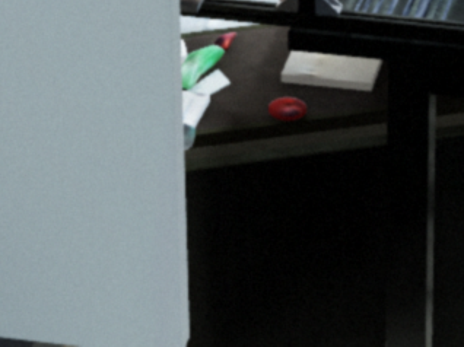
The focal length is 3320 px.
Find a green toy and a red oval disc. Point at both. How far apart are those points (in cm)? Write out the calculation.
Green toy: at (193, 70), depth ≈ 401.0 cm
Red oval disc: at (294, 107), depth ≈ 394.9 cm
Difference across the image ≈ 13.1 cm
Depth difference = 401.0 - 394.9 = 6.1 cm
Straight-line distance = √(difference across the image² + depth difference²) = √(13.1² + 6.1²) = 14.5 cm
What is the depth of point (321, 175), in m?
3.978
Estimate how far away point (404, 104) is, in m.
3.868
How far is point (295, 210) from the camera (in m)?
3.993
